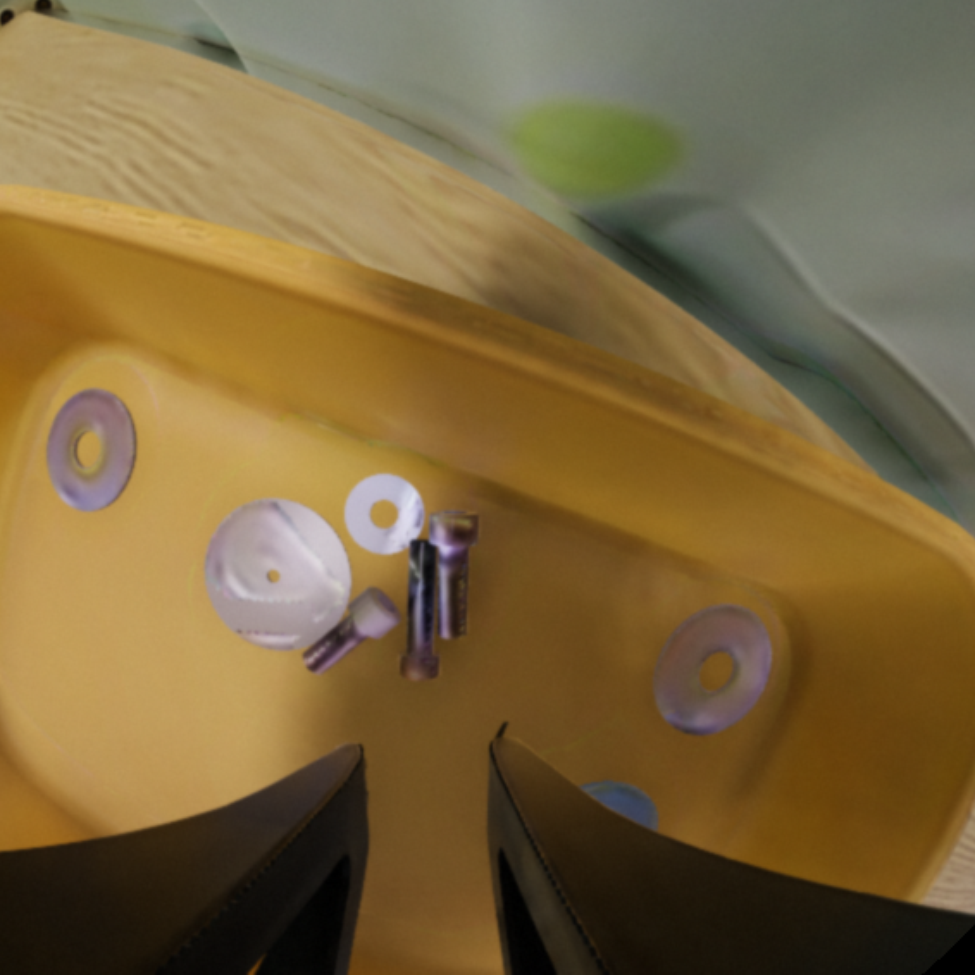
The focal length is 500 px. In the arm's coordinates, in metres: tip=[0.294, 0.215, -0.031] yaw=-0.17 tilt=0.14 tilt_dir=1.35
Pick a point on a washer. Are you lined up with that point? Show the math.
Washer: at (266, 602)
Spot straight below the gripper: (434, 699)
Error right in the image ~ -0.036 m
Error up in the image ~ 0.021 m
Image right, in the arm's axes = (cos(yaw), sin(yaw)) = (cos(-0.17), sin(-0.17)) = (0.986, -0.169)
Image up, in the arm's axes = (-sin(yaw), cos(yaw)) = (0.169, 0.986)
Move = error right * image right + error up * image up = -0.036 * (0.986, -0.169) + 0.021 * (0.169, 0.986) = (-0.032, 0.027) m
Target = tip + move = (0.294, 0.215) + (-0.032, 0.027) = (0.262, 0.242) m
Distance to move = sqrt((-0.032)**2 + 0.027**2) = 0.042 m
Lined up (within 0.02 m)? 0.042 >= 0.02, so no
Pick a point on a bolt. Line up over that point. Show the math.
Bolt: at (421, 643)
Spot straight below the gripper: (434, 699)
Error right in the image ~ -0.002 m
Error up in the image ~ 0.016 m
Image right, in the arm's axes = (cos(yaw), sin(yaw)) = (cos(-0.17), sin(-0.17)) = (0.986, -0.169)
Image up, in the arm's axes = (-sin(yaw), cos(yaw)) = (0.169, 0.986)
Move = error right * image right + error up * image up = -0.002 * (0.986, -0.169) + 0.016 * (0.169, 0.986) = (0.001, 0.016) m
Target = tip + move = (0.294, 0.215) + (0.001, 0.016) = (0.295, 0.231) m
Distance to move = sqrt(0.001**2 + 0.016**2) = 0.016 m
Lined up before moving (within 0.02 m)? 0.016 < 0.02, so yes
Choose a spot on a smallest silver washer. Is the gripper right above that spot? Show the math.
Smallest silver washer: at (391, 484)
Spot straight below the gripper: (434, 699)
Error right in the image ~ -0.008 m
Error up in the image ~ 0.047 m
Image right, in the arm's axes = (cos(yaw), sin(yaw)) = (cos(-0.17), sin(-0.17)) = (0.986, -0.169)
Image up, in the arm's axes = (-sin(yaw), cos(yaw)) = (0.169, 0.986)
Move = error right * image right + error up * image up = -0.008 * (0.986, -0.169) + 0.047 * (0.169, 0.986) = (0.000, 0.048) m
Target = tip + move = (0.294, 0.215) + (0.000, 0.048) = (0.294, 0.263) m
Distance to move = sqrt(0.000**2 + 0.048**2) = 0.048 m
Lined up (within 0.02 m)? 0.048 >= 0.02, so no
